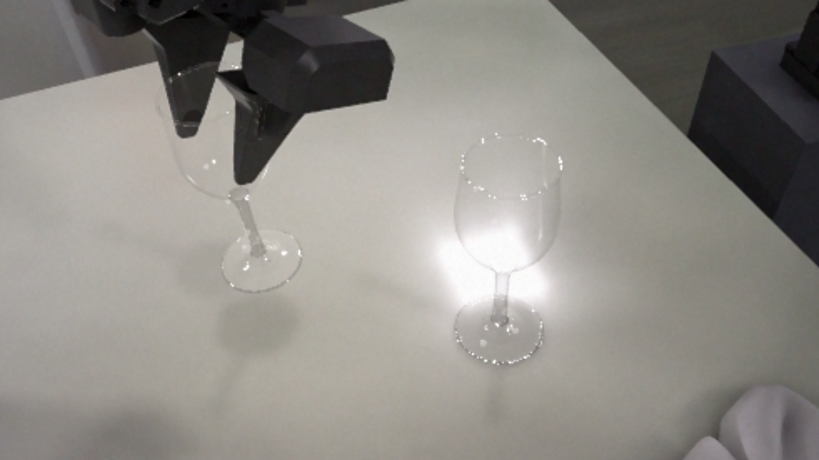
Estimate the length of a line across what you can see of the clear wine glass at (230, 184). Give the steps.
Actual size ≈ 15.1 cm
Opposite edges: (191, 66), (266, 291)
Apparent size = √((266 - 191)² + (291 - 66)²) = 237 px
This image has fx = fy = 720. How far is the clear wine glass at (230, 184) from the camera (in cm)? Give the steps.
Distance from the camera = focal length · actual size / apparent size = 720 · 15.1 / 237 = 45.9 cm
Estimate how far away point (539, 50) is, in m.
0.678
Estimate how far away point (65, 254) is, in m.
0.558
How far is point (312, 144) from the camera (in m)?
0.619
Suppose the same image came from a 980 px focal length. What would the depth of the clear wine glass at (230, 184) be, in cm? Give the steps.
Distance from the camera = focal length · actual size / apparent size = 980 · 15.1 / 237 = 62.4 cm
